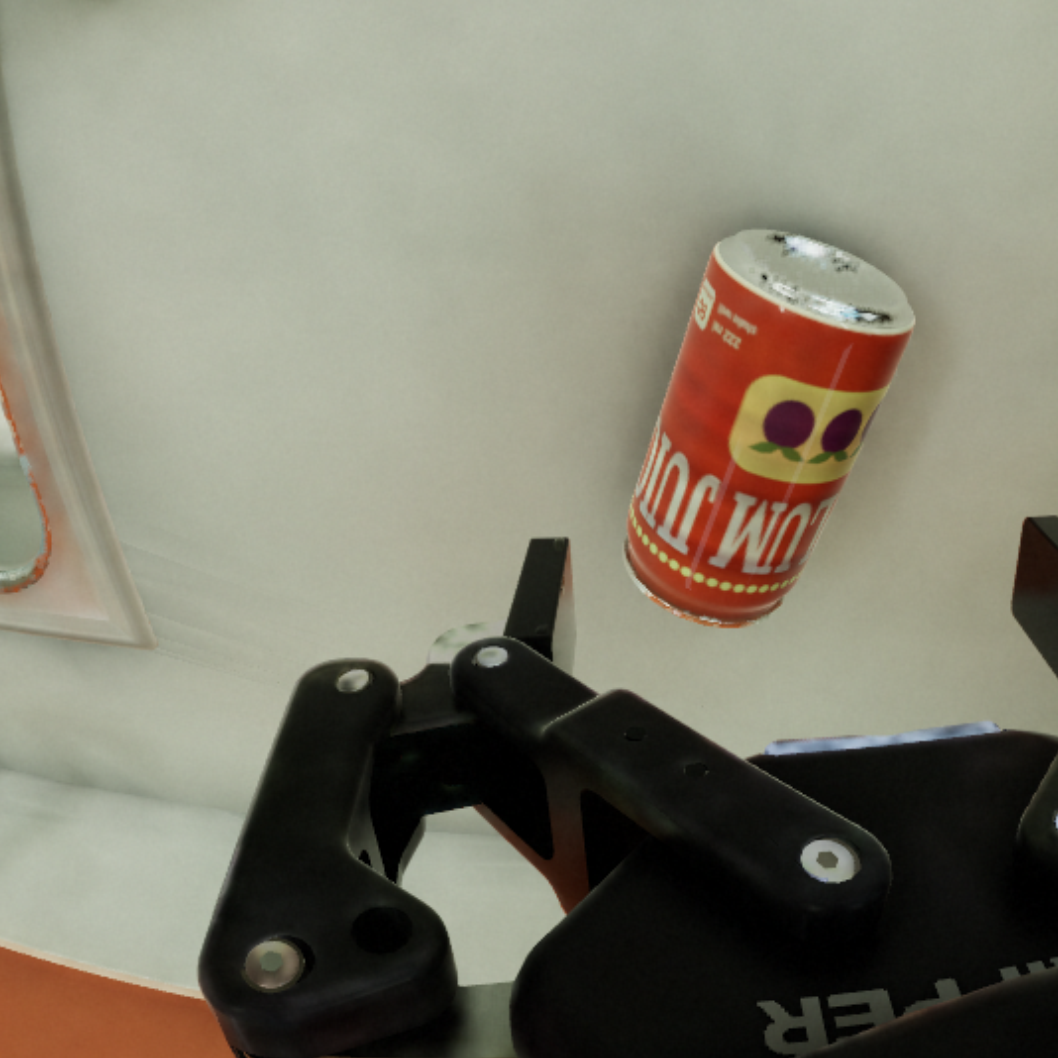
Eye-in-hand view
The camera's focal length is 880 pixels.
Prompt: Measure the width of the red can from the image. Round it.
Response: About 5 cm across.

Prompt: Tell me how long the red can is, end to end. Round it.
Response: 11 cm or so.

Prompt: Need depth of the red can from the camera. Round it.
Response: Estimated at 23 cm.

